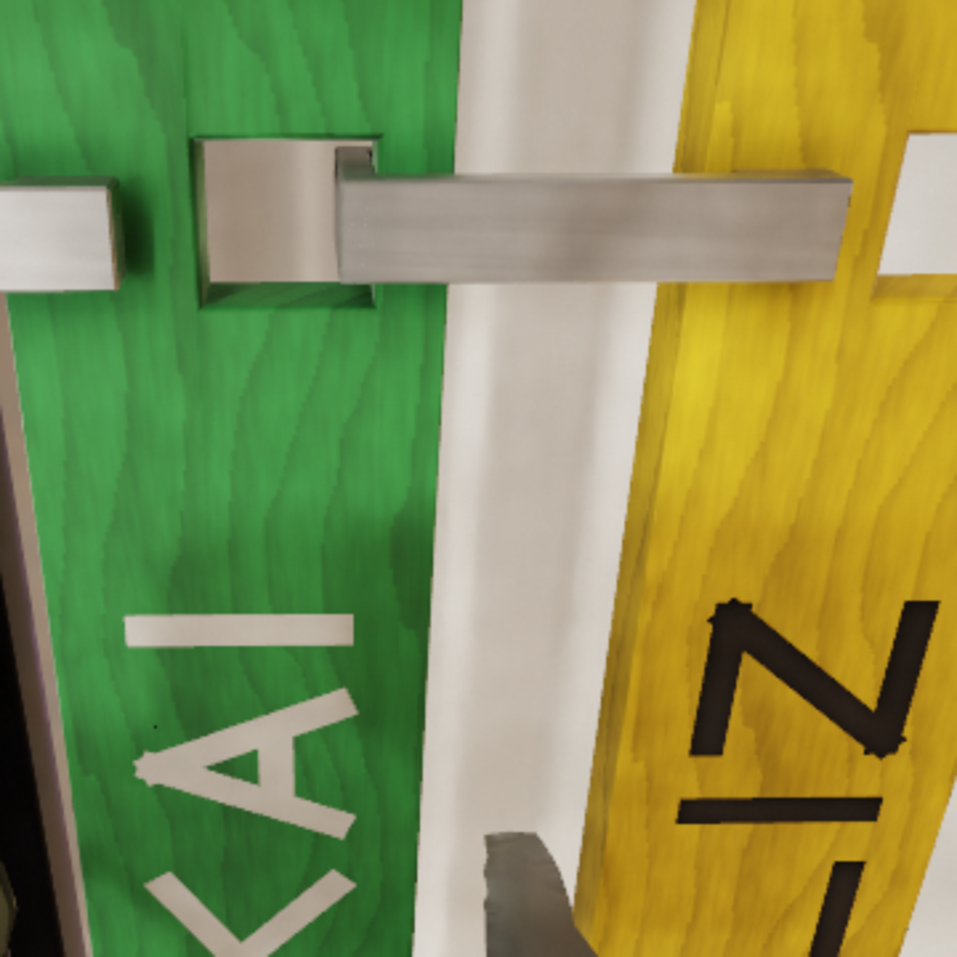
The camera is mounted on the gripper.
Input: What forward advance puts the fingertips level with the green slat at pixel (224, 716)?
Output: 10 mm
Input: What's the sideways correction so the jaws line up with the point at (402, 501)?
Output: right 15 mm
Input: lateral delta fingertips to the green slat at pixel (224, 716)
Output: left 2 mm
Input: How far forward is the point at (402, 501), measured from the fingertips along where the gripper points?
Output: 10 mm
Input: In order to align with the point at (875, 838), should the arm translate left or right?
Output: right
Input: Camera frame question: should the TCP go up or down to point at the green slat at pixel (224, 716)?
Output: up
